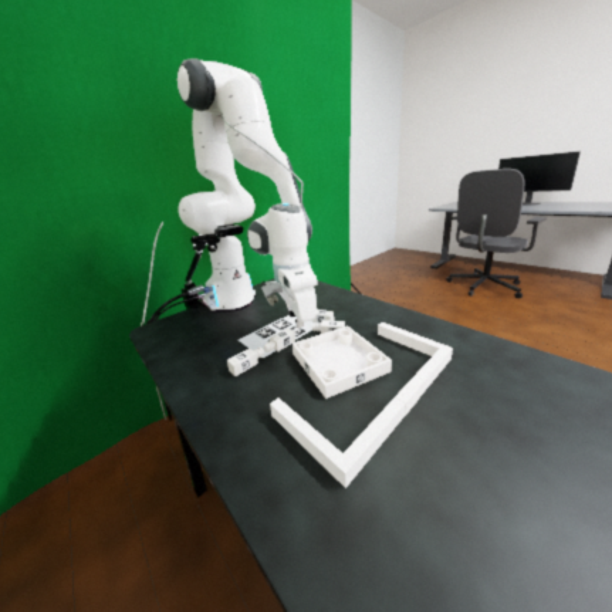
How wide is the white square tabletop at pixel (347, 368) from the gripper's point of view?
169 millimeters
